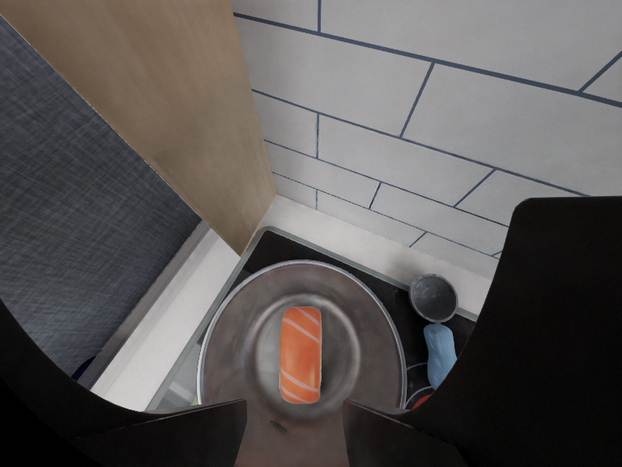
Prompt: How far must the end effector travel sideways and vertically to aim directly at point (349, 182)? [centimeters] No need to be exact.
Response: Depth aside, aligning with point (349, 182) needs a move of 4 centimeters right and 11 centimeters up.

Prompt: How far is point (179, 343) laterally from where the fingertips are? [centimeters] No need to be exact.
Response: Seen from the wrist camera, point (179, 343) is offset from the fingertips by 10 centimeters left.

Prompt: would 4 centimeters of forward travel leave the gripper short of point (349, 182)
True or false?
Response: True

Prompt: Would the gripper still be short of point (249, 271) after advancing 20 centimeters in the direction it points? True or false?
Response: False

Prompt: Should the TCP slide left or right to align with point (249, 271)?
Response: To grasp point (249, 271), the jaws have to slide left.

